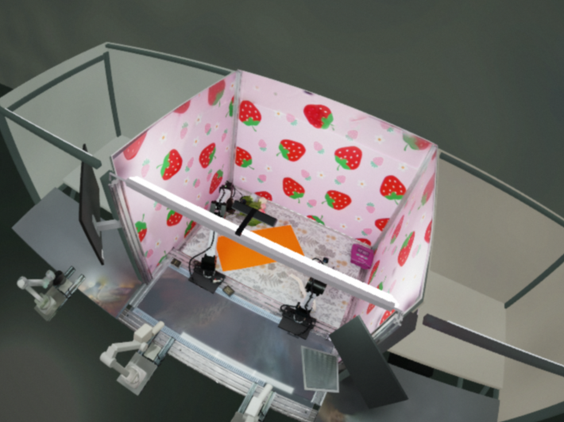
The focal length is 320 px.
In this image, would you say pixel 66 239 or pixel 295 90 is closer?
pixel 295 90

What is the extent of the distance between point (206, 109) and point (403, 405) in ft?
6.680

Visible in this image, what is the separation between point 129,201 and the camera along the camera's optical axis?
1.345m

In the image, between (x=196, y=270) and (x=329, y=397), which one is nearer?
(x=329, y=397)

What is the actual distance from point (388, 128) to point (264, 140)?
32.50 inches

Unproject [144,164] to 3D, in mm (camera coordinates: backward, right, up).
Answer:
(-1353, -633, 215)

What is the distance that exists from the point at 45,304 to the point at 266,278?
1395mm

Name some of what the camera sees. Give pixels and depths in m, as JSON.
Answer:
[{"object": "purple packet", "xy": [362, 258], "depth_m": 2.089}]

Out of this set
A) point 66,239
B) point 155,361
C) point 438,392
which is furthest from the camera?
point 66,239

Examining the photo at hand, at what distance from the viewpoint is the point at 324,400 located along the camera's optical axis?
1476 millimetres

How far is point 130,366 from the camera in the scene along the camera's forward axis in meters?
1.312

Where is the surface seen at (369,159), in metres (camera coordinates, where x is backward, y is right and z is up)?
(-1.825, 0.526, 0.308)

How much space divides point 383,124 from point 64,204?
232.0 cm

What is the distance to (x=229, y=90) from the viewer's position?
70.94 inches

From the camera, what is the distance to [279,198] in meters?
2.370

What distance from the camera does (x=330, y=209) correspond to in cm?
222.6

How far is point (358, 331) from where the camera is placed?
109.7 cm

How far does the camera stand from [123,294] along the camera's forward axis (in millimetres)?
1695
